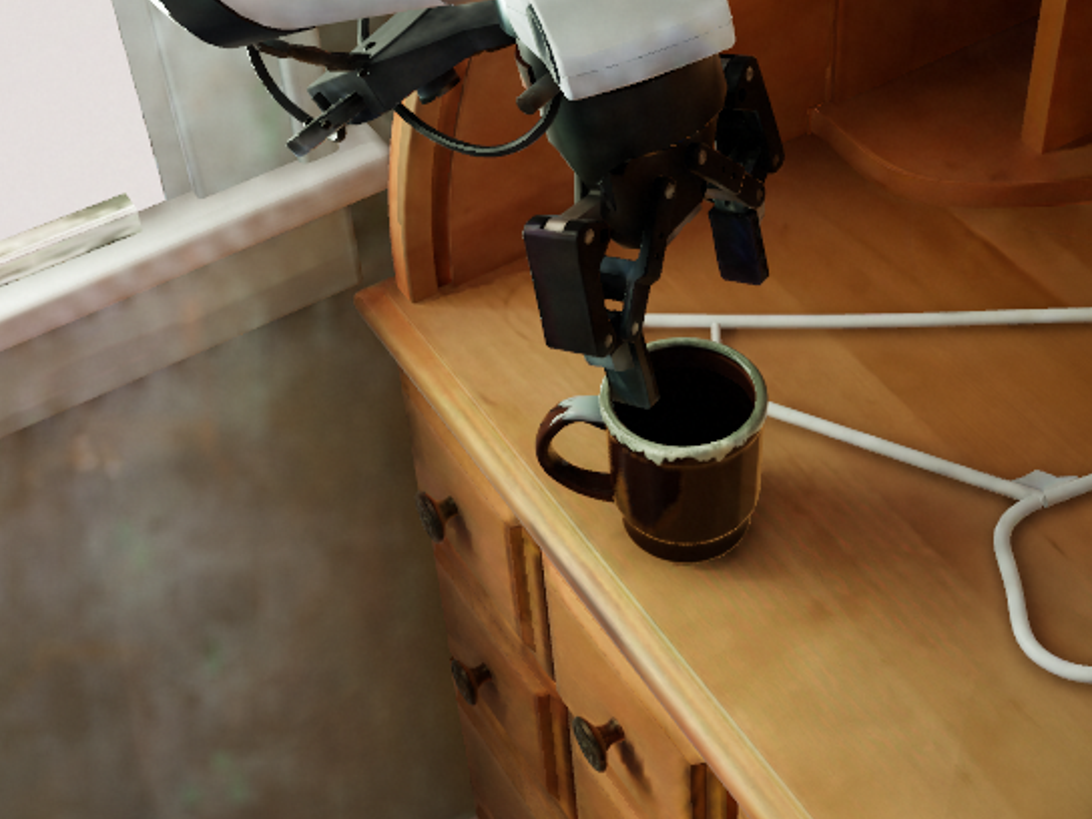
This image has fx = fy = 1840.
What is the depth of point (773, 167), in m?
0.806
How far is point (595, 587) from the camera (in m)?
0.884
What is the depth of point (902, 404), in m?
0.933
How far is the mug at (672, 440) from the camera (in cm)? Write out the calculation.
Real size: about 9.3 cm
Edges: (618, 509), (742, 353)
Apparent size = sqrt((742 - 618)^2 + (509 - 353)^2) = 199 px
Distance = focal length * real size / apparent size = 1840 * 9.3 / 199 = 86.0 cm
